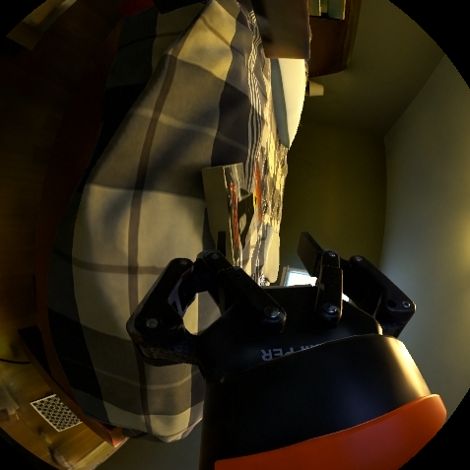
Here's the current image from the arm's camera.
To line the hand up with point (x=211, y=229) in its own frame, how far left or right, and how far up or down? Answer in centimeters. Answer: To line the gripper up with point (x=211, y=229) in its own frame, it should move 4.6 cm left and 1.1 cm down.
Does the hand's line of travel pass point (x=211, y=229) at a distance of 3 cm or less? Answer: No.
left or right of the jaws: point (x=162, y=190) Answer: Left, judging by the image.
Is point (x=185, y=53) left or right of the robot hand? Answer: Looks like left.
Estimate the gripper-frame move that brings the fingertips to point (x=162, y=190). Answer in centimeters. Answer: Shift 9.1 cm left, 3.5 cm up and 2.8 cm forward.
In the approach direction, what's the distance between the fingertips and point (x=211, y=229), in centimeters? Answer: 4.4 cm from the fingertips.
